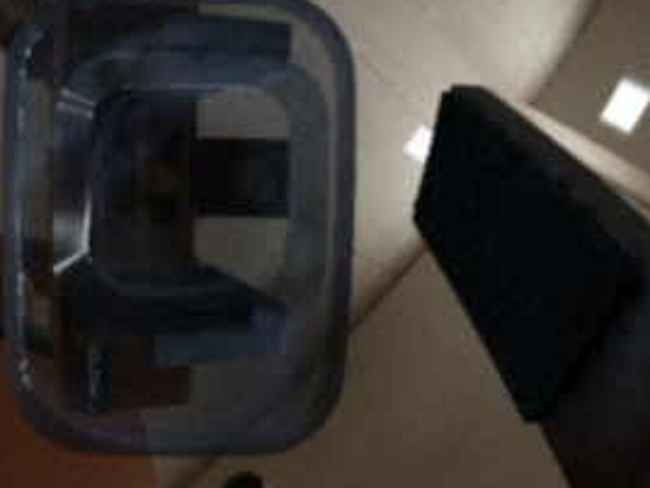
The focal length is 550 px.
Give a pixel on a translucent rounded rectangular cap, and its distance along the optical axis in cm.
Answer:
(226, 129), 9.4 cm

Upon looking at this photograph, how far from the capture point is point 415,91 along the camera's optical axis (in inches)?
44.69

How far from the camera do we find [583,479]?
50 mm

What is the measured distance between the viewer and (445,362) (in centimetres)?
127.4

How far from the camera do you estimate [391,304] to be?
4.733ft

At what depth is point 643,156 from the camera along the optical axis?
0.832 m

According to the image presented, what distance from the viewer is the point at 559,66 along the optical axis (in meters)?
0.792

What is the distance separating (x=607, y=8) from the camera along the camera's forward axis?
0.527 m

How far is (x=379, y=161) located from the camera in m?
1.191

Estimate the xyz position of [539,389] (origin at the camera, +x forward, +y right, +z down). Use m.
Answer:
(0.056, 0.024, 0.016)
